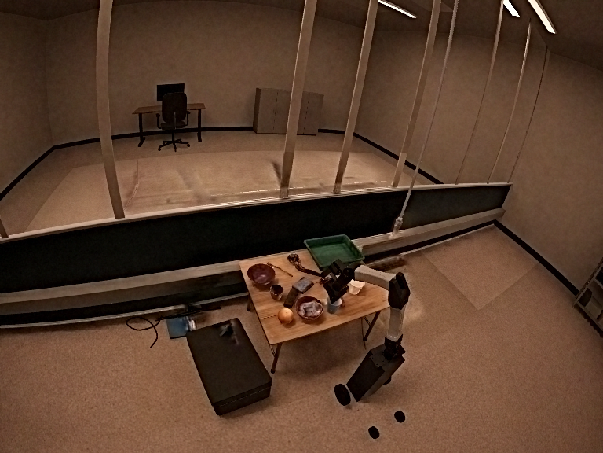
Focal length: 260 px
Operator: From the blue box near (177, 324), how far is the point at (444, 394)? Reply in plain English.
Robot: Estimated: 190 cm.
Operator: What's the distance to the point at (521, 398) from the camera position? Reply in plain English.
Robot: That's 124 cm.
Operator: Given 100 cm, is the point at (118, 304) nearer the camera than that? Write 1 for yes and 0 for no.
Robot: 0
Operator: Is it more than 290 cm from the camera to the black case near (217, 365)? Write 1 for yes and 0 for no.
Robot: 0
